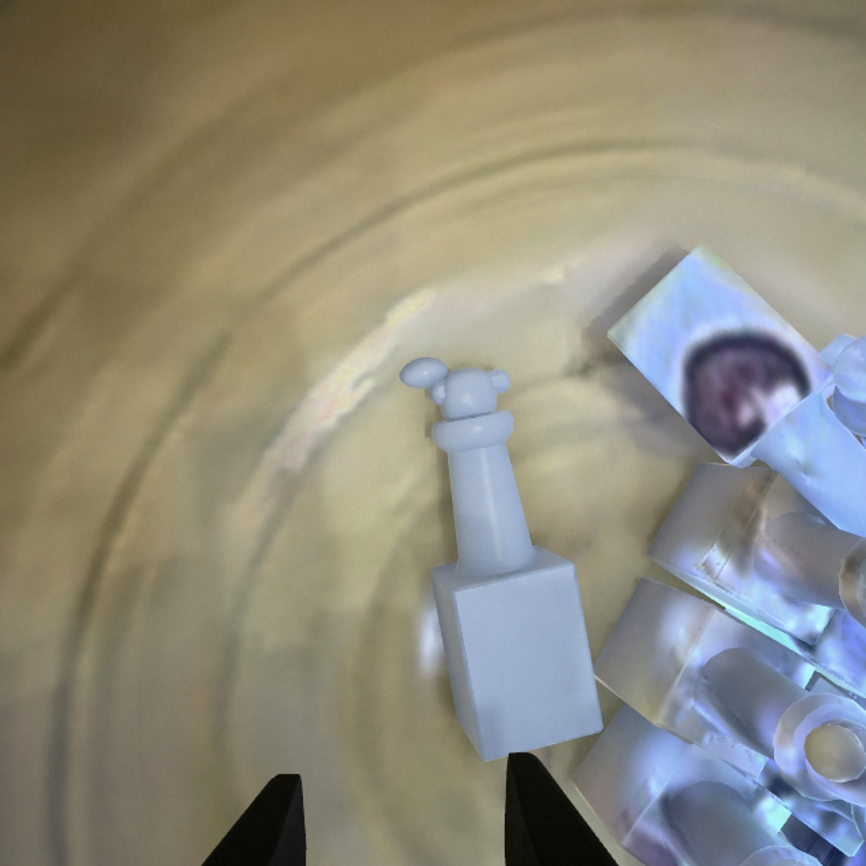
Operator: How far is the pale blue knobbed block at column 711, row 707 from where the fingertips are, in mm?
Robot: 75 millimeters
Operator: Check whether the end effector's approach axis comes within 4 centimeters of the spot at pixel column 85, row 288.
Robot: no
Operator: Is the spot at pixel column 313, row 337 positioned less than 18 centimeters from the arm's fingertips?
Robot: yes
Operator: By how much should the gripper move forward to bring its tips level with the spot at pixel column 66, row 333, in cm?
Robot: 4.2 centimeters
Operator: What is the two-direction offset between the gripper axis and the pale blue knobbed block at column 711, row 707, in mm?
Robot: right: 52 millimeters, down: 26 millimeters
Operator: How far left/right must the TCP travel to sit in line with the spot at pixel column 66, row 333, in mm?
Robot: left: 47 millimeters
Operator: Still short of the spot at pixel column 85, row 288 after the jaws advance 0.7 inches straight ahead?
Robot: yes
